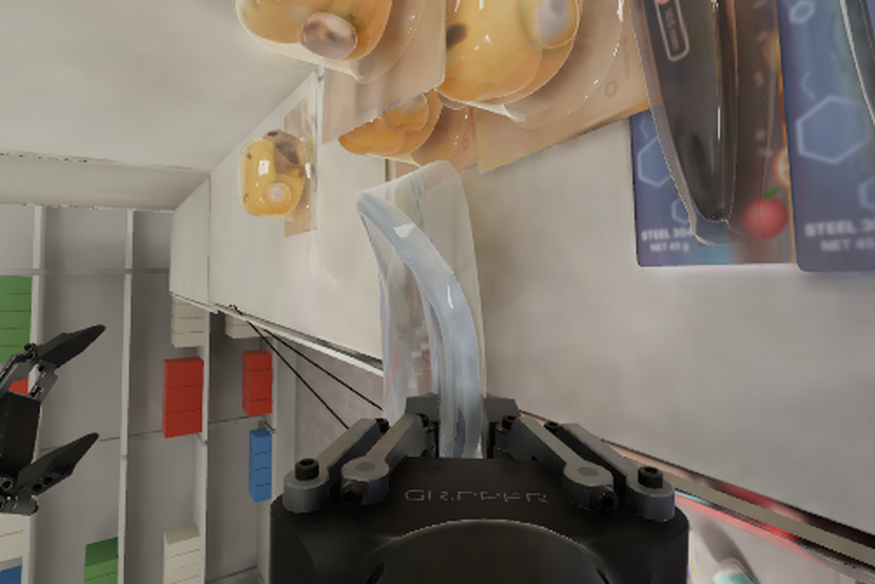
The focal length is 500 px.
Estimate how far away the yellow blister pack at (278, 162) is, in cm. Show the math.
Physical size ≈ 8.7 cm
Edge pixels: (239, 162), (316, 162)
Size in pixels = 316 − 239 = 77 px
Distance from the camera = focal length × physical size ÷ size in pixels = 500 × 8.7 ÷ 77 = 56.5 cm
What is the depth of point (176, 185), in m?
1.357
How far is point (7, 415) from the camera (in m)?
0.400
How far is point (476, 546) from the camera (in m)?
0.078
